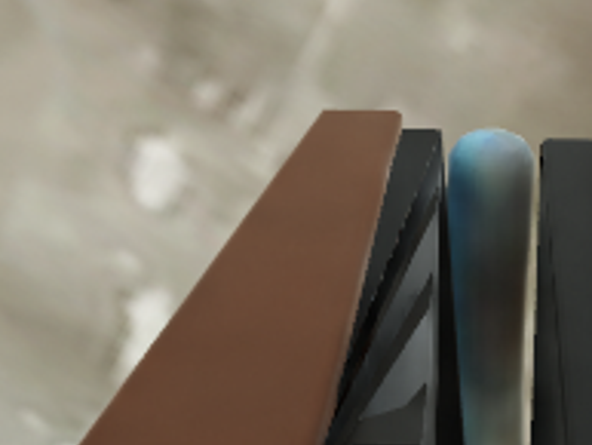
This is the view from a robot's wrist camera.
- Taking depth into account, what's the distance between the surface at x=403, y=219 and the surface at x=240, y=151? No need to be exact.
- That's roughly 7 centimeters.
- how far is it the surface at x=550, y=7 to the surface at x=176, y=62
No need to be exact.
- It's about 4 centimeters.
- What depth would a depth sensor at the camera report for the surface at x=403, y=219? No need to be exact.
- It's roughly 5 centimeters from the lens.
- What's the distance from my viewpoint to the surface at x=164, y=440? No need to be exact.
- Estimated at 4 centimeters.
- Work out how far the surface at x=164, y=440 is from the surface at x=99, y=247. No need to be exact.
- It's about 10 centimeters.
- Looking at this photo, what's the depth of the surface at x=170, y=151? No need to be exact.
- About 13 centimeters from the camera.
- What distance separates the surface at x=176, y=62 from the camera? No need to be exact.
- 12 centimeters.
